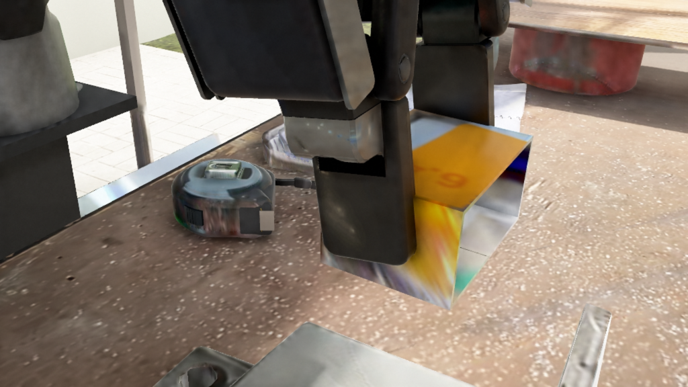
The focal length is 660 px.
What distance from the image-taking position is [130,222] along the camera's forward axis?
0.474 metres

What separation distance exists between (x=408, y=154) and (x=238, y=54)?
0.148 feet

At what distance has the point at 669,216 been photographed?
50.7 centimetres

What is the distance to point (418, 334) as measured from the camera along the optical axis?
374mm

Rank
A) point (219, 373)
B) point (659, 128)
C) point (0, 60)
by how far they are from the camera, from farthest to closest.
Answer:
point (659, 128) → point (0, 60) → point (219, 373)

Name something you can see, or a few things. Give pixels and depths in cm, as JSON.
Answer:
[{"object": "tape measure", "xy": [232, 196], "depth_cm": 44.9}]

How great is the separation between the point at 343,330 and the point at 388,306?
3.5cm

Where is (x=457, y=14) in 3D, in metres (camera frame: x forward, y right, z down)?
(0.173, 0.030, -0.047)

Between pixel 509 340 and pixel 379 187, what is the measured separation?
10.31 inches

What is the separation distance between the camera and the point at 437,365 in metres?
0.352

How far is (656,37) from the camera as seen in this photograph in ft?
2.182

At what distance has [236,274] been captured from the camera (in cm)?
42.1

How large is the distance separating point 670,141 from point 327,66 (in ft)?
2.059

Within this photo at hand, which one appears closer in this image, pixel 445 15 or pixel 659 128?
pixel 445 15

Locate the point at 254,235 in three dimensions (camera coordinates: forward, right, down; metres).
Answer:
(0.457, -0.062, 0.029)

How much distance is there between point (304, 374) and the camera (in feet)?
0.728

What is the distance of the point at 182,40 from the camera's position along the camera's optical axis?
0.116 metres

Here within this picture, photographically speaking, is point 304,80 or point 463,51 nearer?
point 304,80
